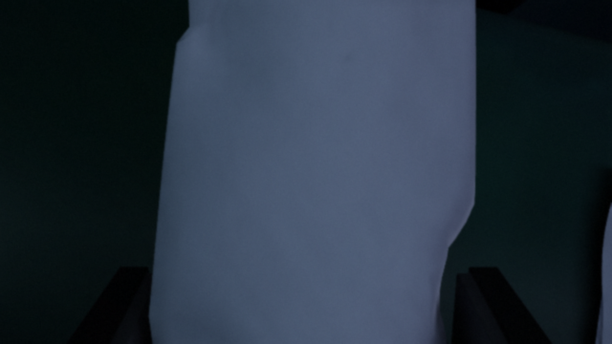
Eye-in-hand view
Prompt: What distance separates the spot at (220, 228) from the camera?
Response: ~11.4 cm

Prompt: Which is further into the scene, the white sheet at pixel (600, 328) or the spot at (82, 326)?
Response: the white sheet at pixel (600, 328)

Prompt: I need to know: is the spot at (159, 60) over 10 cm from the camera? Answer yes or no.
Response: yes

Prompt: So how far away from us is the spot at (408, 175) in this picture?
Response: ~11.7 cm

Prompt: Need to know the nearer one: the spot at (4, 51) or the spot at (333, 311).
Response: the spot at (333, 311)

Prompt: Please verify whether the lens is less than 5 cm from the spot at (247, 253). Answer yes or no.
Response: no

